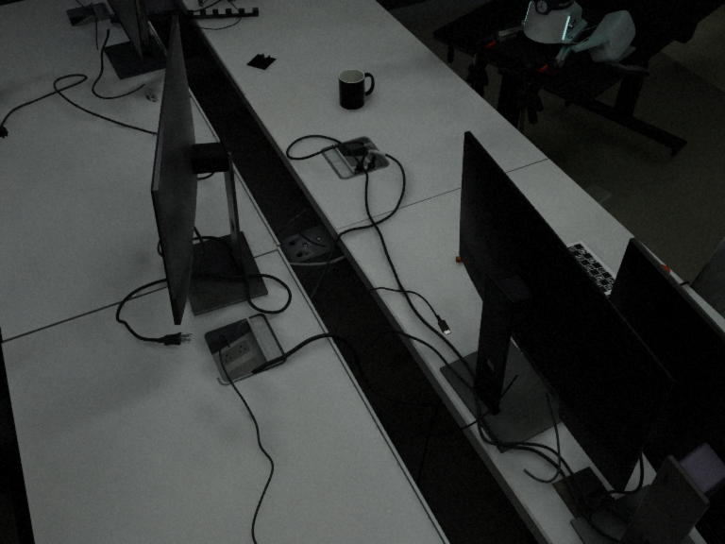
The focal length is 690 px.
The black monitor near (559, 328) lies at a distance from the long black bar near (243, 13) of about 6.5 feet.
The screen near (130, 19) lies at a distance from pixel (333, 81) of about 2.1 feet.
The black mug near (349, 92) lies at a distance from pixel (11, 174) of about 3.3 feet.
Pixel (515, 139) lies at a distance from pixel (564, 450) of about 3.4 feet.
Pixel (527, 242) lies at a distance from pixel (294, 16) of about 5.9 feet.
